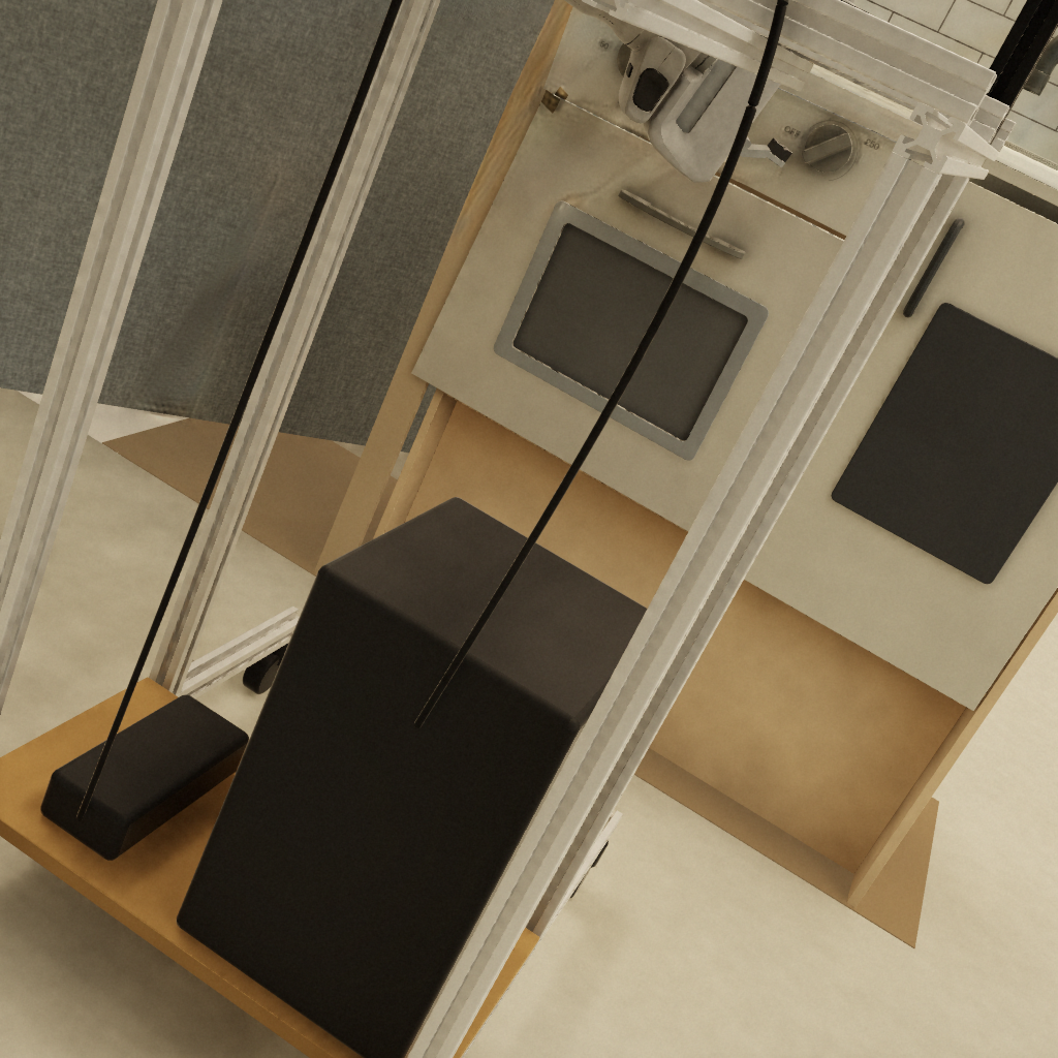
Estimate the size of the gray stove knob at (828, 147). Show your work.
Real size ≈ 3.9 cm
Opposite edges: (817, 170), (839, 126)
Size in pixels = √((839 − 817)² + (170 − 126)²) = 49 px
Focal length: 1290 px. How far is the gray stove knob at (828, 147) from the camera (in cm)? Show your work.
Depth = focal length × real size / size in pixels = 1290 × 3.9 / 49 = 102.7 cm
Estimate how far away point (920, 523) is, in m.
1.148
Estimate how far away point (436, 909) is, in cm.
69.4
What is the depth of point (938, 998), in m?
1.189
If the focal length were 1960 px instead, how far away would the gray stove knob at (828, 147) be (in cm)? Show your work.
Depth = focal length × real size / size in pixels = 1960 × 3.9 / 49 = 156.0 cm
